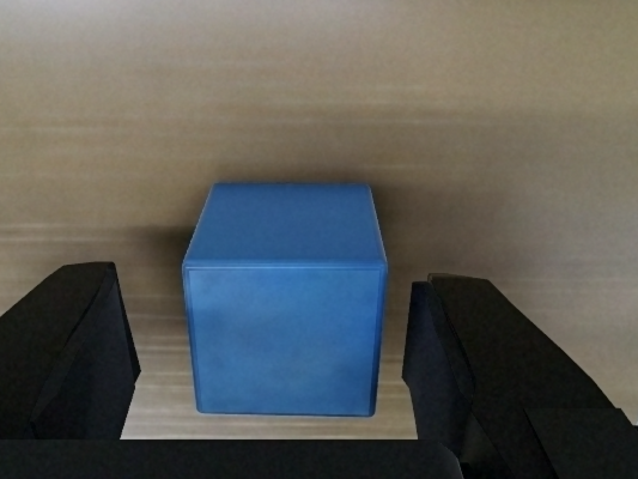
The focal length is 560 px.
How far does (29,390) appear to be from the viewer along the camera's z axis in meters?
0.067

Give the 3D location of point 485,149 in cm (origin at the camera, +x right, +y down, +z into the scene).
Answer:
(2.9, -1.6, 10.1)

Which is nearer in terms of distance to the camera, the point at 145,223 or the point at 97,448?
the point at 97,448

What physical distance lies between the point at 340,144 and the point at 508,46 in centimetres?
3.1

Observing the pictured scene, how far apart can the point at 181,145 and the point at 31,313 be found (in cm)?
3.8

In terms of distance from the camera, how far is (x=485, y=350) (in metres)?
0.075

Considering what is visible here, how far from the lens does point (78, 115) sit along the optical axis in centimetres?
9.6

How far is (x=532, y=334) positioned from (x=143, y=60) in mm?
74

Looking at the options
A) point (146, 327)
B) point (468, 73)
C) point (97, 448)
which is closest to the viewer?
point (97, 448)

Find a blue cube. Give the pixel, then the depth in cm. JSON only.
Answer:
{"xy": [315, 276], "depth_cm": 7.9}

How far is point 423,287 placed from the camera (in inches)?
3.67

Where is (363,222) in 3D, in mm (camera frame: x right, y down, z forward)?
(7, -3, 89)

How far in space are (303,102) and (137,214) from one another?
0.126 feet

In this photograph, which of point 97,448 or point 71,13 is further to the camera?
point 71,13

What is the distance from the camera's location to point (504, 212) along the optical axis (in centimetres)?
10.7

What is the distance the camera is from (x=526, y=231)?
10.9 cm

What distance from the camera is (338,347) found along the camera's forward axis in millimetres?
86

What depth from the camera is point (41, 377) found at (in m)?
0.069
